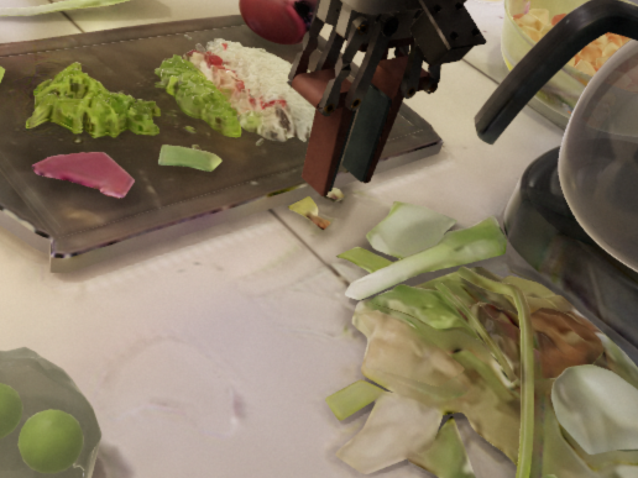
how far between the spot at [351, 150] and the green vegetable scrap at [440, 316]
Use metres. Answer: About 0.116 m, straight-line.
Does the camera see the green vegetable scrap at [440, 316] at a greater distance than the spot at [0, 95]? Answer: No.
Is it the spot at [147, 88] or the spot at [79, 268] that's closer to the camera? Answer: The spot at [79, 268] is closer to the camera.
How much distance separates the camera from the spot at [566, 406], in metres? Answer: Close to 0.411 m.
